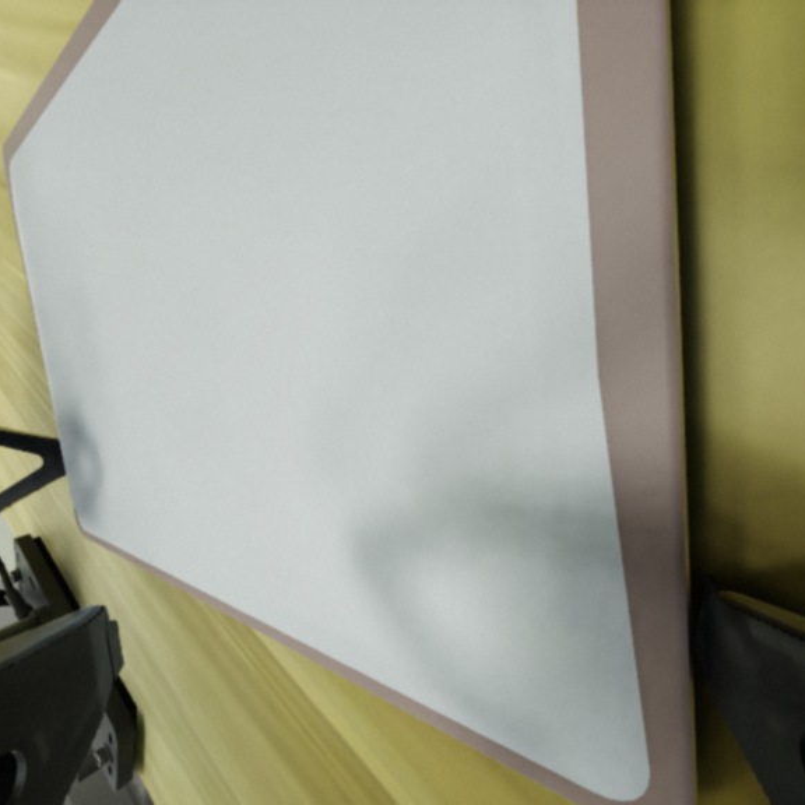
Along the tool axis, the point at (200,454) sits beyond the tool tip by 8 cm.
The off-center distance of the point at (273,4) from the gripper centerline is 3 cm left.
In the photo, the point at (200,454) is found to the left of the gripper.
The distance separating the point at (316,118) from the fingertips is 10 cm.
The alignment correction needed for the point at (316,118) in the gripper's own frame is 2 cm left and 9 cm up.
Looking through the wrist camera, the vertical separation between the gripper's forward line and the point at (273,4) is 11 cm up.
